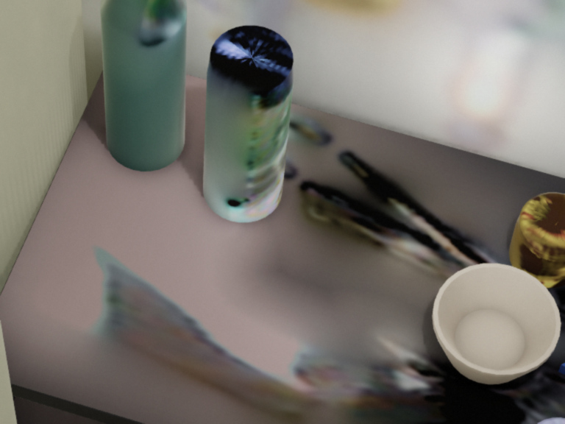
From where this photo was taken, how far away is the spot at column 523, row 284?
1.47 m
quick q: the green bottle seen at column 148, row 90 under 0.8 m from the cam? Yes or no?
no
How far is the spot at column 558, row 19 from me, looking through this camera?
1.43 m
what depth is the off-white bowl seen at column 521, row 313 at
1.48 m
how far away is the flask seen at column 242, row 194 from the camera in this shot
1.50 m
